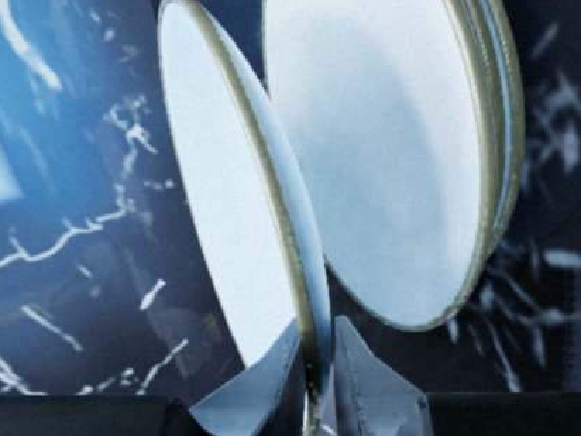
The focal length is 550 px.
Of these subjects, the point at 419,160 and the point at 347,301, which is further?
the point at 347,301

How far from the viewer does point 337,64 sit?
0.212 metres

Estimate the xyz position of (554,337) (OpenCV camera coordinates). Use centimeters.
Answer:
(9.3, 4.2, 18.4)

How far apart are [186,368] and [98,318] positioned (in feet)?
0.396

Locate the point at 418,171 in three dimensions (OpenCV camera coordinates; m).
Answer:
(0.042, -0.015, 0.179)

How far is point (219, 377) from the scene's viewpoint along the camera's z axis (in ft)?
2.150

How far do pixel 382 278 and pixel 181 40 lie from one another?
0.360ft

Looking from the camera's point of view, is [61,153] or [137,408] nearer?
[137,408]

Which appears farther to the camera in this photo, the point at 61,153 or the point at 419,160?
the point at 61,153

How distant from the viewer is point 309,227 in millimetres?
129

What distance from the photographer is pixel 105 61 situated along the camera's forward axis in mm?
510

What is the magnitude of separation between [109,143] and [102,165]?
0.022 metres

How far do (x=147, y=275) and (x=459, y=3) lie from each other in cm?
50.5

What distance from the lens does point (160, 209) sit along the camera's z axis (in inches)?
22.37

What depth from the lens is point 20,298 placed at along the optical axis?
53.3cm

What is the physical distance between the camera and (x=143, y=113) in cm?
53.6

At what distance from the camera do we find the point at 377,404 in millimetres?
81
